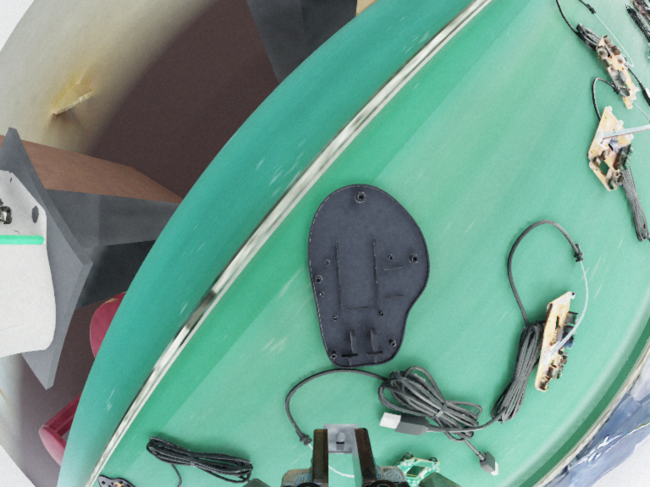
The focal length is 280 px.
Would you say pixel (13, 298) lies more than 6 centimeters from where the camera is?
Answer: yes
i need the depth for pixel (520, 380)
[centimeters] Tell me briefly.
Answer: About 16.0 centimeters.
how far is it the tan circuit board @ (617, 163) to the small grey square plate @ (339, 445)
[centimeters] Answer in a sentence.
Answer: They're about 30.8 centimeters apart.
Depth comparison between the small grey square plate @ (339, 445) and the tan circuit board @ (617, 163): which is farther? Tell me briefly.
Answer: The tan circuit board.
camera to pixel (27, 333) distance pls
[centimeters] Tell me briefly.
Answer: 13.4 centimeters from the camera.
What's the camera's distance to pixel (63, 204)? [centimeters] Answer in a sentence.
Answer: Its depth is about 23.4 centimeters.
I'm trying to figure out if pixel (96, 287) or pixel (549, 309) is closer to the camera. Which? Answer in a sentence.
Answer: Pixel (549, 309) is in front.
